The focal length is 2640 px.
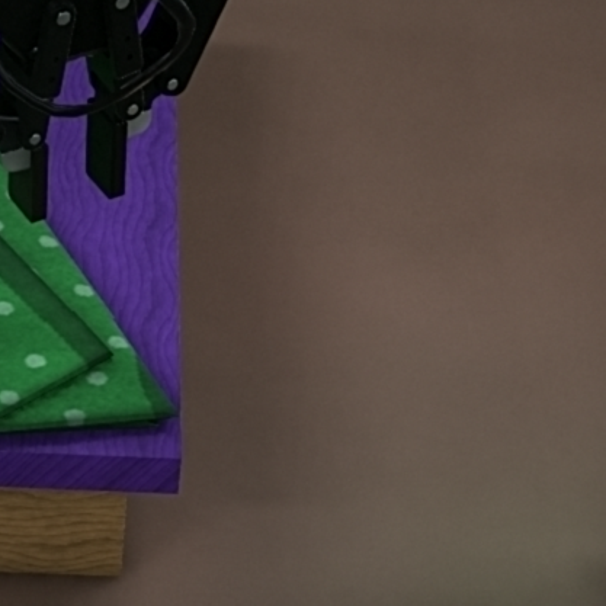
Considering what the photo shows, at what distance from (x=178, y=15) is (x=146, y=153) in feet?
1.197

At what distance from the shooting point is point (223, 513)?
1.167m

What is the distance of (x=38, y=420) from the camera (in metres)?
1.057

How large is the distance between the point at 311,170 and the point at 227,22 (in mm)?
141

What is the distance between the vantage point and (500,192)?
4.504 ft

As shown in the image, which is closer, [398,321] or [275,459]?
[275,459]

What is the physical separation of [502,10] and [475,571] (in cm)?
45.5

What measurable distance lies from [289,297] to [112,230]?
0.144 meters

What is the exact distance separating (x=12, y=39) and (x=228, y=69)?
17.45 inches

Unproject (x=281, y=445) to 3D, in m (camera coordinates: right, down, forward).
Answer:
(-0.010, 0.065, 1.205)

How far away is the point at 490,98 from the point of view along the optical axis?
1.439m

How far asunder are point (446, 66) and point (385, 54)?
0.034m

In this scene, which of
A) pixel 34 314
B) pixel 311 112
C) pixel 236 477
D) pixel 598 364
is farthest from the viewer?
pixel 311 112

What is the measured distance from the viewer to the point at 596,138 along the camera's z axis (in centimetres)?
141.9

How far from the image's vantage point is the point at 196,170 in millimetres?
1362

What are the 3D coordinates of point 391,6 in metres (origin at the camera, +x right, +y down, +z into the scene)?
(0.050, -0.168, 1.501)

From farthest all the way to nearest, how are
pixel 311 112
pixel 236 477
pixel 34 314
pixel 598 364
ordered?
pixel 311 112 → pixel 598 364 → pixel 236 477 → pixel 34 314

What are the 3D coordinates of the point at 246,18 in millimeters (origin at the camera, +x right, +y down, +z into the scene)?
(-32, -159, 1477)

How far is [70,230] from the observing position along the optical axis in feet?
3.836

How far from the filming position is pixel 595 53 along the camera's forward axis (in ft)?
4.868

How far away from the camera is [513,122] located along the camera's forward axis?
1423 millimetres

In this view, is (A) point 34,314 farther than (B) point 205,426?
No

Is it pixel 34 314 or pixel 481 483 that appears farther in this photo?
pixel 481 483
